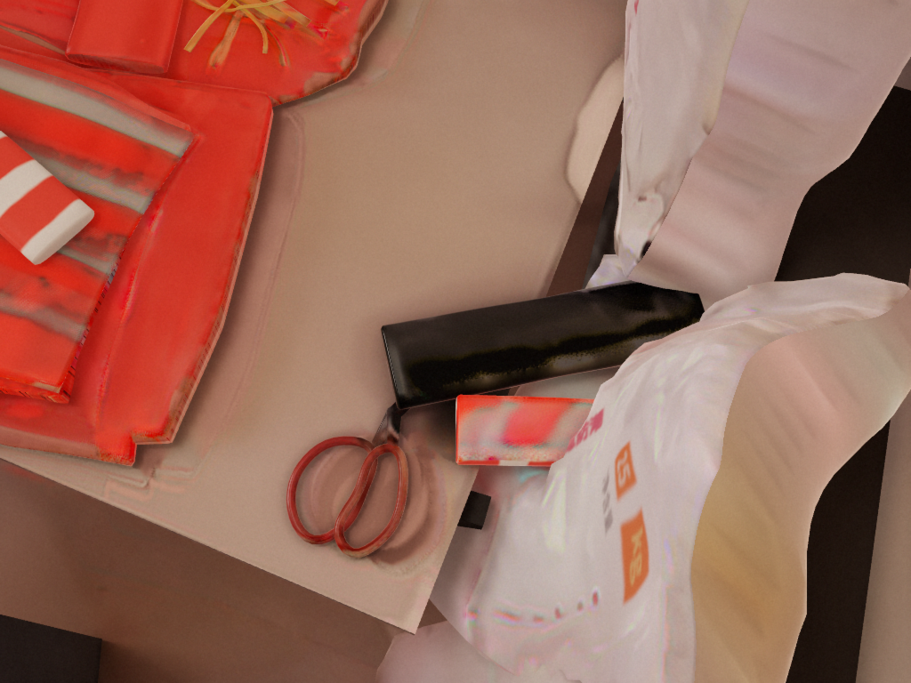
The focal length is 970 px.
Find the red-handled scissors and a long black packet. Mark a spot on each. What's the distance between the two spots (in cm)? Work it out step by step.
Red-handled scissors: at (362, 484), depth ≈ 90.2 cm
Long black packet: at (503, 357), depth ≈ 94.3 cm
Difference in the image plane ≈ 17.8 cm
Depth difference = 94.3 - 90.2 = 4.1 cm
Distance = √(difference in the image plane² + depth difference²) = √(17.8² + 4.1²) = 18.3 cm
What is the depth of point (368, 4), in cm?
107.1
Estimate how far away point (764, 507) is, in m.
0.668
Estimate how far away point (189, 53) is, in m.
1.054
